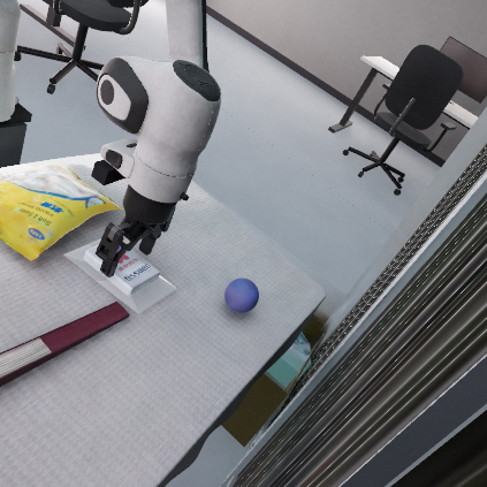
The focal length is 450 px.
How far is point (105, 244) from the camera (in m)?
0.65
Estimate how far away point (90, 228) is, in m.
0.80
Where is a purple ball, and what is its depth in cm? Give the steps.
Pixel: (240, 299)
Edge pixels: (229, 283), (253, 307)
Size in pixels = sqrt((253 - 229)^2 + (307 - 283)^2) = 34 px
Real size: about 5.8 cm
Distance = focal length * real size / size in pixels = 450 * 5.8 / 34 = 76.8 cm
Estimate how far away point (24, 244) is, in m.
0.67
